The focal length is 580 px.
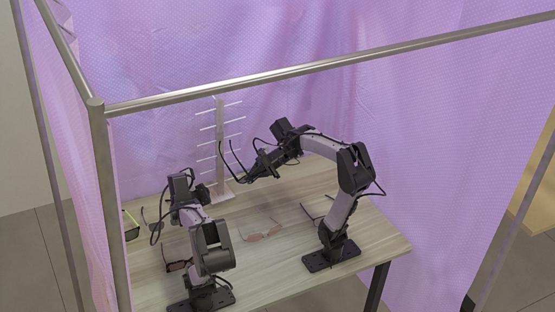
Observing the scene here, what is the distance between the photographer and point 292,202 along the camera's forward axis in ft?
6.901

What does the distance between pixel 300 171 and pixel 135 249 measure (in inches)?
27.67

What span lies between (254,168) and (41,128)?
2.169 ft

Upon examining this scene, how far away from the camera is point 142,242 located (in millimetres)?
1902

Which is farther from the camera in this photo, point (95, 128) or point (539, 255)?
point (539, 255)

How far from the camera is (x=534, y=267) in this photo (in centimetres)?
293.6

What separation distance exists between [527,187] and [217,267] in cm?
144.3

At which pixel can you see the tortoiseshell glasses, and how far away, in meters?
(171, 267), 1.803 meters

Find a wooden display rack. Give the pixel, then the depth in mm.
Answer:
[215, 194], 2095 mm

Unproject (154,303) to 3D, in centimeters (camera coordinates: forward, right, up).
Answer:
(172.0, -36.5, -43.8)

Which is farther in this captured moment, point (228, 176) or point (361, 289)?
point (361, 289)

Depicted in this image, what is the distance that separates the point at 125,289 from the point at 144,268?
878 millimetres

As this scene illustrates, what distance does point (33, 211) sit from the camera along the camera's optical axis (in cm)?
299.0

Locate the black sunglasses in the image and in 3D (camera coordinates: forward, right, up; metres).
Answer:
(250, 180), at (1.824, -0.086, -0.078)

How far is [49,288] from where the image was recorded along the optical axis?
8.603ft

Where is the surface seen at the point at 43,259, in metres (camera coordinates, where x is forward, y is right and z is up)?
(2.753, -1.114, -0.492)

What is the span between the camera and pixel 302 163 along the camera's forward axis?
7.488 feet

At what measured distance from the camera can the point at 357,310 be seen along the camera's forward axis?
8.695 ft

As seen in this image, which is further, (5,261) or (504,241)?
(5,261)

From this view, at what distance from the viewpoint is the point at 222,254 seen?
1.404 meters

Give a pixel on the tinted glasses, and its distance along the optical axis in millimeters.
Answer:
[276, 230], 1963 millimeters
